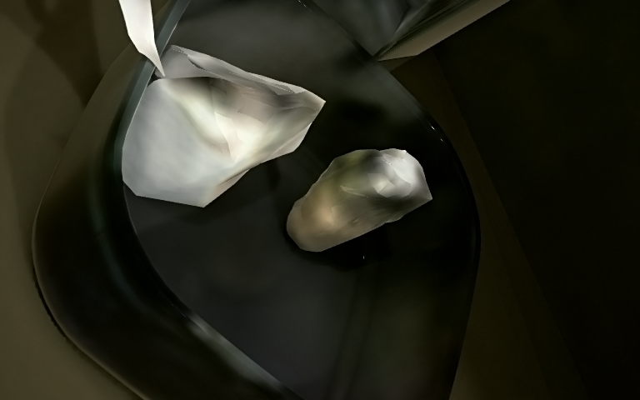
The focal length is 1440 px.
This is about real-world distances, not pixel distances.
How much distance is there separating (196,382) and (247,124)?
74 millimetres

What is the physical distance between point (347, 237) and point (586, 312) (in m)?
0.145

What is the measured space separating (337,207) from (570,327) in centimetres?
16.4

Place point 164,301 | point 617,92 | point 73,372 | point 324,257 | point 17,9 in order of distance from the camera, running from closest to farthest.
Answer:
point 164,301 → point 73,372 → point 17,9 → point 324,257 → point 617,92

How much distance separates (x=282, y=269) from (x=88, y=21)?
3.97 inches

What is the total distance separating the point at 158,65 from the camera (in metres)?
0.391

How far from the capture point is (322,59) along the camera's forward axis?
464mm

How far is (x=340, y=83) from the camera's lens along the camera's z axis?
0.470 meters

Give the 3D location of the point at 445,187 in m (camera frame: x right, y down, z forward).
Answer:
(0.042, -0.004, 0.479)

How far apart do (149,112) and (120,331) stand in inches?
2.51

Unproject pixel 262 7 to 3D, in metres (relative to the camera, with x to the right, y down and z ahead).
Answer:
(-0.018, -0.061, 0.451)

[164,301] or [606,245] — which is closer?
[164,301]

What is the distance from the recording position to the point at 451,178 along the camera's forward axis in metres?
0.477

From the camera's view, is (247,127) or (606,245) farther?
(606,245)

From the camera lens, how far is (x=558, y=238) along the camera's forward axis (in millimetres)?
568

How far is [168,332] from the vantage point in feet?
1.231

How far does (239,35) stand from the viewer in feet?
1.511

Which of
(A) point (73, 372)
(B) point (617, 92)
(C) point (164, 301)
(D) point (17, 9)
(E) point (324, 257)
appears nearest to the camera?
(C) point (164, 301)

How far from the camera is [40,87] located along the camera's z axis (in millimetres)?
433

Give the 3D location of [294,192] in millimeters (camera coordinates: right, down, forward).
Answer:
(-9, -3, 485)

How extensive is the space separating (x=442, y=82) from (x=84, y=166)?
233 millimetres

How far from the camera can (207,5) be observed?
1.449ft

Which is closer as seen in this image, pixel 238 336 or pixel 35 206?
pixel 35 206
